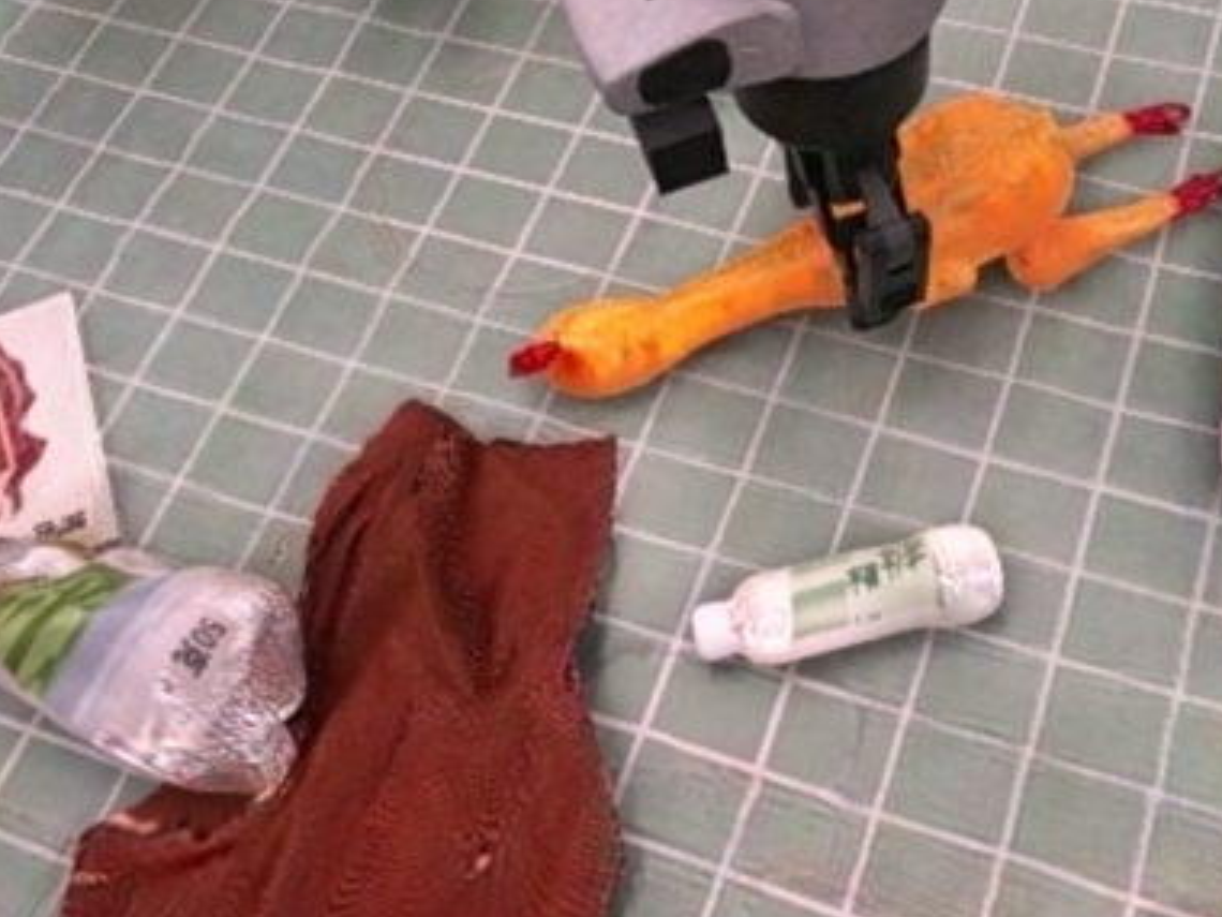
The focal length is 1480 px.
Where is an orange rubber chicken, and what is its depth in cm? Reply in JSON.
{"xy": [1021, 181], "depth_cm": 62.0}
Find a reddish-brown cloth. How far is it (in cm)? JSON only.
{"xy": [432, 709], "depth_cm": 56.6}
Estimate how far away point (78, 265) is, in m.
0.719
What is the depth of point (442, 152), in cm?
73.5
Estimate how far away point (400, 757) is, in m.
0.558
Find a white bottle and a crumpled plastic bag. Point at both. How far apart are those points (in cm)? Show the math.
White bottle: pixel (802, 600), depth ≈ 55.7 cm
Crumpled plastic bag: pixel (146, 645), depth ≈ 54.7 cm
Difference across the image ≈ 24.4 cm
Depth difference = 55.7 - 54.7 = 1.0 cm
Total distance = √(difference across the image² + depth difference²) = √(24.4² + 1.0²) = 24.4 cm
